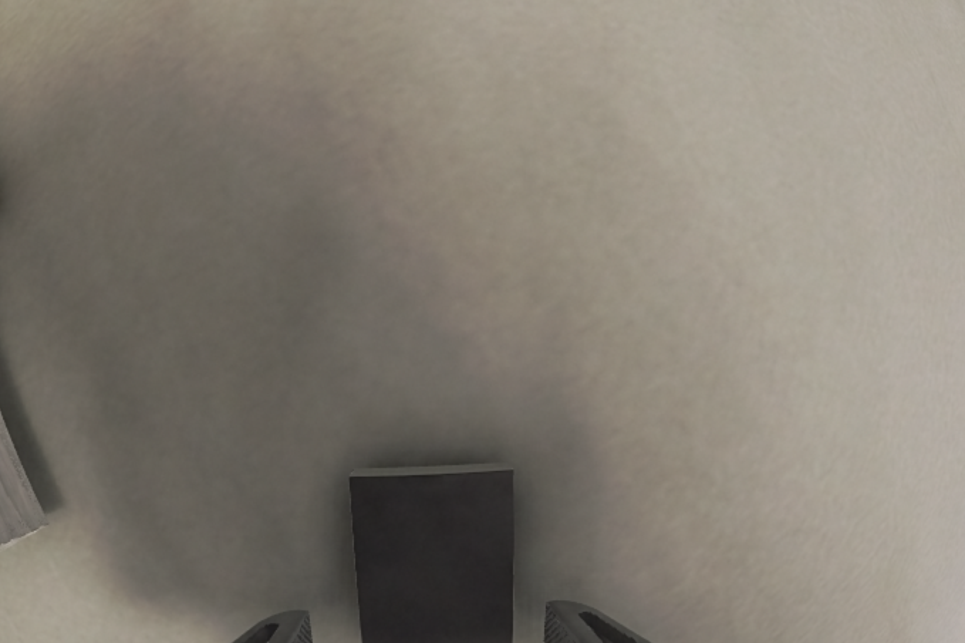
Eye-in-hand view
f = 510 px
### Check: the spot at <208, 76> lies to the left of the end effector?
Yes.

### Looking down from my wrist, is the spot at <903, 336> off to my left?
No.

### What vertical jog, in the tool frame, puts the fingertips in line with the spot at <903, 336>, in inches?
2.3 inches up.

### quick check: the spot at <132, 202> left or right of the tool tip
Left.

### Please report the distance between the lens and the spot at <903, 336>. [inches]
~3.9 inches.

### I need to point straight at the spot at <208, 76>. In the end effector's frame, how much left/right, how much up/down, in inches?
2.0 inches left, then 4.6 inches up.

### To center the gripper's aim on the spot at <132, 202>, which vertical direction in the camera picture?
Up.

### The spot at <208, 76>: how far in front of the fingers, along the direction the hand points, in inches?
~0.4 inches.

